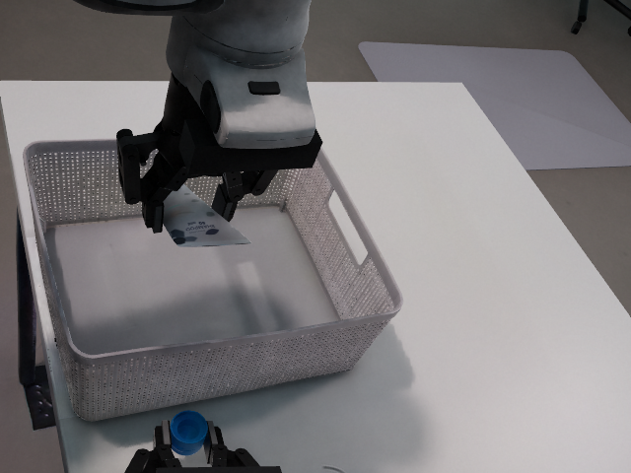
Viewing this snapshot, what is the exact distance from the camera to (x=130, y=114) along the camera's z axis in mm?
1045

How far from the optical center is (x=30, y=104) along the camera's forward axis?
1.00m

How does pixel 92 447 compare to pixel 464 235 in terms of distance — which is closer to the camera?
pixel 92 447

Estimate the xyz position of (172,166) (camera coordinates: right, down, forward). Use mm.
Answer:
(-110, -54, 577)

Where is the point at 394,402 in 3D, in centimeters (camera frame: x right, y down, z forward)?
(9.0, 18.8, 85.0)

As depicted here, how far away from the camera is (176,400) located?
2.506 feet

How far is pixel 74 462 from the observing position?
70.3 centimetres

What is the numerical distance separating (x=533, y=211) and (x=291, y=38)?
2.528 ft

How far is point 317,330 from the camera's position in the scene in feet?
2.42

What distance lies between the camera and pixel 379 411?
32.92 inches

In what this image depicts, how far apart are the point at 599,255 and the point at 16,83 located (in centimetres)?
188.9

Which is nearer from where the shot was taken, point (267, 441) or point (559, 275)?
point (267, 441)

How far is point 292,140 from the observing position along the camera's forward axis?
481 millimetres

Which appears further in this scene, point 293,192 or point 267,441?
point 293,192

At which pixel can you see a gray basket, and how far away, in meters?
(272, 298), 0.896 meters

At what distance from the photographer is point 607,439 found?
0.90 metres

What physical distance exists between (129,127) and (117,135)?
1.602ft

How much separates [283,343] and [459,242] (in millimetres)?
411
